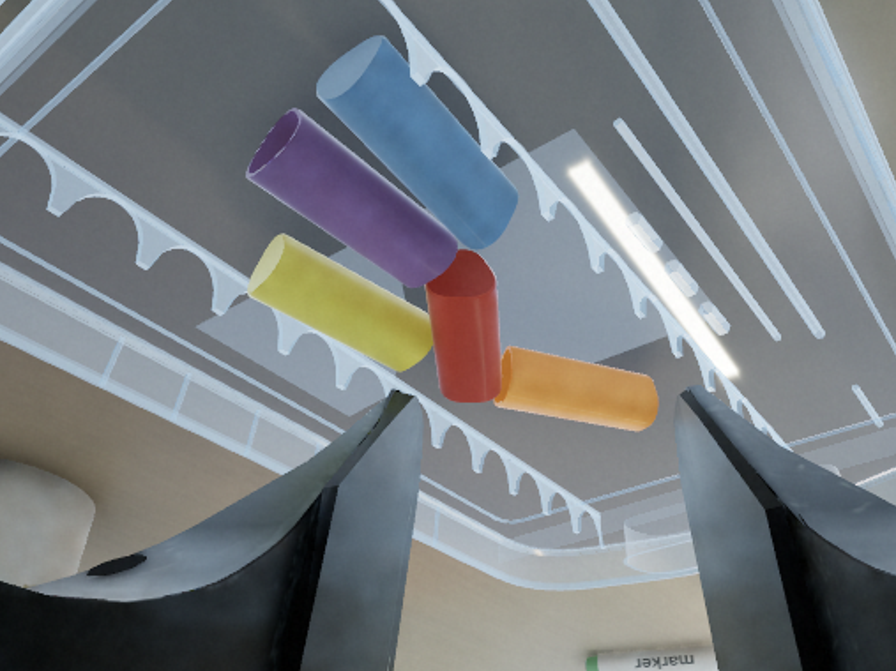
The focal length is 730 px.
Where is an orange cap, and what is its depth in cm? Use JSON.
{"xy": [557, 387], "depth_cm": 14.6}
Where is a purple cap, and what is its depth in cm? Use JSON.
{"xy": [297, 182], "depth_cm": 10.5}
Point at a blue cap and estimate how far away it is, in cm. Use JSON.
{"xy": [472, 188], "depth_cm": 10.8}
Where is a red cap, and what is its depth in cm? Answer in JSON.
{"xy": [465, 297], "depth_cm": 12.3}
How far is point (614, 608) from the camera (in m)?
0.29
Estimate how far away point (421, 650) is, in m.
0.33
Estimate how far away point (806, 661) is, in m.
0.08
